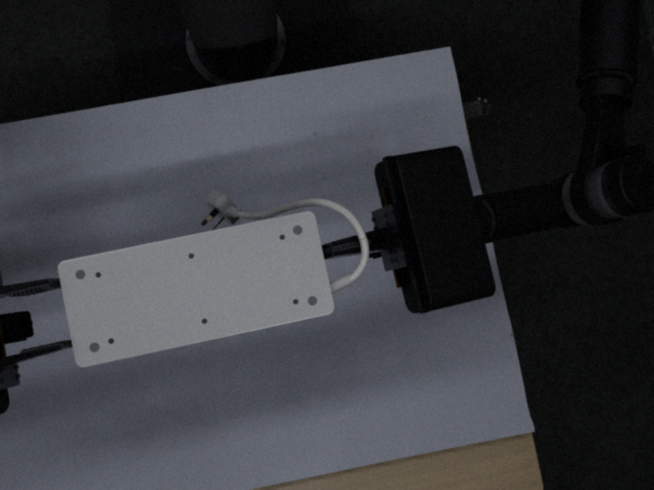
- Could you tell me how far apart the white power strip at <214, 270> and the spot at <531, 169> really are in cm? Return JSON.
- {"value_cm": 112.4}
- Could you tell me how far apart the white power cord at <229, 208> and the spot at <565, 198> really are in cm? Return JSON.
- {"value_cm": 34.7}
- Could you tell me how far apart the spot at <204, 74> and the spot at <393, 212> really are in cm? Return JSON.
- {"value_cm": 96.2}
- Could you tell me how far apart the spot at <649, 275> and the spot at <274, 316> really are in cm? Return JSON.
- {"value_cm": 122.4}
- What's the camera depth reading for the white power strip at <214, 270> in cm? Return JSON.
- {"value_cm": 57.3}
